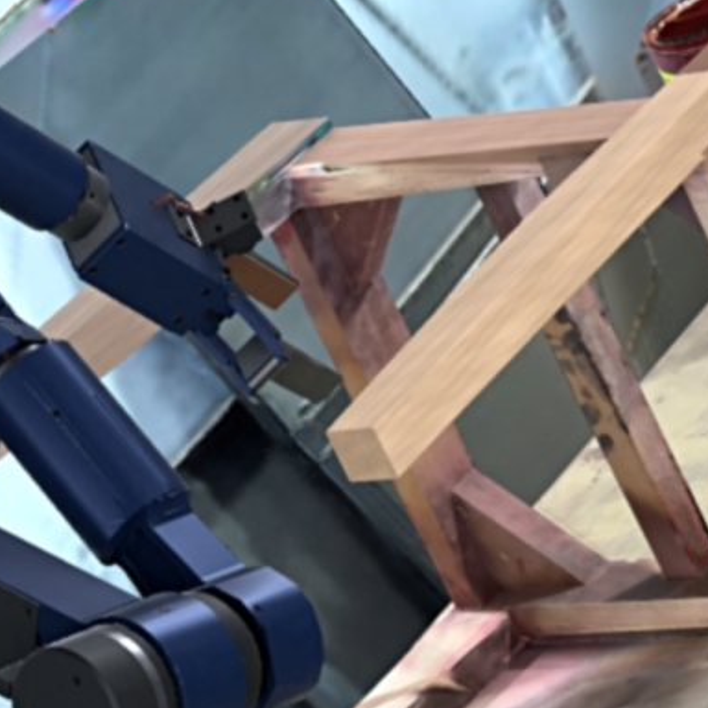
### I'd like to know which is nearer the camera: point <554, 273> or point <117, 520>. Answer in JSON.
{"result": "point <117, 520>"}

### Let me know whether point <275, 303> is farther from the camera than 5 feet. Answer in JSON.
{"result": true}

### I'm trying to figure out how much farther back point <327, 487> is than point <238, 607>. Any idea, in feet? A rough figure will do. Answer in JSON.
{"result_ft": 7}

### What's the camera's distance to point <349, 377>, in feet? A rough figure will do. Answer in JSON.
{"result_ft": 13}

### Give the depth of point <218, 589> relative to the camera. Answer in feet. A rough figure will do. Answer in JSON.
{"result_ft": 8}

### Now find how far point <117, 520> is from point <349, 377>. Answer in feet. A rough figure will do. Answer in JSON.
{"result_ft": 4}

